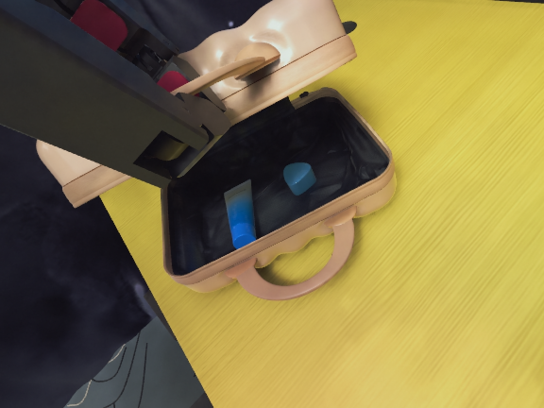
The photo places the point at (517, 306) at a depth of 0.273 metres.
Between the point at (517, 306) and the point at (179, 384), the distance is 1.200 metres.
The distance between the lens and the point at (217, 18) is 0.923 metres.
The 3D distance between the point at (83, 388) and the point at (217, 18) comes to 1.468 metres.
